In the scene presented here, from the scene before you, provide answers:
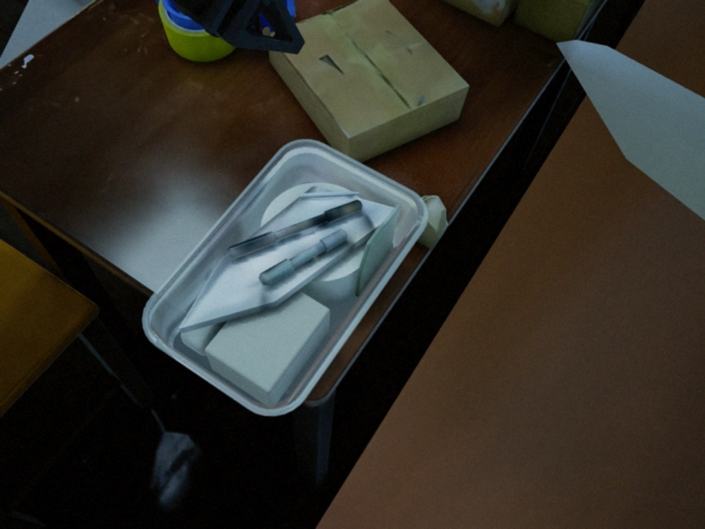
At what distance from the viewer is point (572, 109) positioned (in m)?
1.698

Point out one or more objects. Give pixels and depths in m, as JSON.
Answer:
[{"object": "flat brown box", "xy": [396, 77], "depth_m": 0.706}, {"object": "wooden chair", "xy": [29, 320], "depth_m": 0.916}, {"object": "white block", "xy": [292, 333], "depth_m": 0.550}]

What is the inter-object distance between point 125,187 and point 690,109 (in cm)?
66.6

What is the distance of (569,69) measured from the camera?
1270mm

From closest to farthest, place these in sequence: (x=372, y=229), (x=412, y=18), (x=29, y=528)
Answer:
1. (x=372, y=229)
2. (x=412, y=18)
3. (x=29, y=528)

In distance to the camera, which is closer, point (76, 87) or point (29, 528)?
point (76, 87)

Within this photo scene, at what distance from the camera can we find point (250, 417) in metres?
1.324

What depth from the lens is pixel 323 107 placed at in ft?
2.256

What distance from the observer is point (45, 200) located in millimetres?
664

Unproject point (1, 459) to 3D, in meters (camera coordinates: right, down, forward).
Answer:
(-0.703, 0.390, 1.256)

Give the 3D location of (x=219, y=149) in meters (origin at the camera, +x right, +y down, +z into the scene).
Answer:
(-0.151, -0.131, 0.710)

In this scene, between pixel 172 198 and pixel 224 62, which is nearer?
pixel 172 198

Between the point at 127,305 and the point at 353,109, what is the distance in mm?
949

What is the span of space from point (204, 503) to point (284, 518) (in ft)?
0.527

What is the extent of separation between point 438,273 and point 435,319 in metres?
0.122

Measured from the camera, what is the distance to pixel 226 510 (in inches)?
48.52

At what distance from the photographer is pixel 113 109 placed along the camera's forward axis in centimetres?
72.9

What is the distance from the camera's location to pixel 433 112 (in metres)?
0.707
